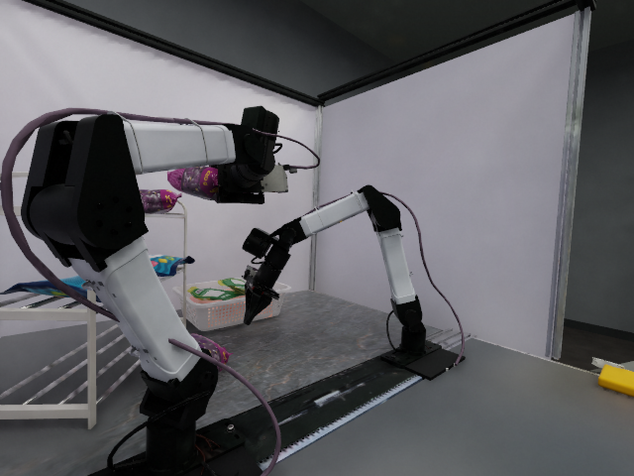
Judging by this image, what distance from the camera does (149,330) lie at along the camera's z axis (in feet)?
1.16

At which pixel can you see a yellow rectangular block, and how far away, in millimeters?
[619, 385], 666 millimeters

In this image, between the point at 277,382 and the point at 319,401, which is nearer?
the point at 319,401

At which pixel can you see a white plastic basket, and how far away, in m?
(200, 323), 0.925 m

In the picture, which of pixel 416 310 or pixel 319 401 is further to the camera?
pixel 416 310

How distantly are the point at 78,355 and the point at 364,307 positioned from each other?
0.94 meters

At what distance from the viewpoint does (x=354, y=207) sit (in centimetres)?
78.4

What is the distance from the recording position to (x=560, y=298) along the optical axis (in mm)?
831

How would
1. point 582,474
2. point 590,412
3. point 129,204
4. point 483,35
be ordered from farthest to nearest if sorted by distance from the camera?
point 483,35 → point 590,412 → point 582,474 → point 129,204

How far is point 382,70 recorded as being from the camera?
4.146ft

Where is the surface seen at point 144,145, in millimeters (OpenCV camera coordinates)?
(-187, -100, 330)

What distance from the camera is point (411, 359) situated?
2.518ft

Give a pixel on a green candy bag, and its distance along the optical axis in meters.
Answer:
(226,295), 0.999 meters

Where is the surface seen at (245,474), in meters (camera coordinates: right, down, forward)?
(-0.096, 0.316, 0.408)

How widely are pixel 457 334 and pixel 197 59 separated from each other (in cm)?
135.1

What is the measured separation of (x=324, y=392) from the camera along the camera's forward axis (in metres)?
0.63

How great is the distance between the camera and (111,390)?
0.56m

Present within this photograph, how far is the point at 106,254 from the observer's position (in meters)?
0.29

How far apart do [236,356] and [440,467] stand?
0.51m

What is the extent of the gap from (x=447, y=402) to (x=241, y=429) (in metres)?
0.40
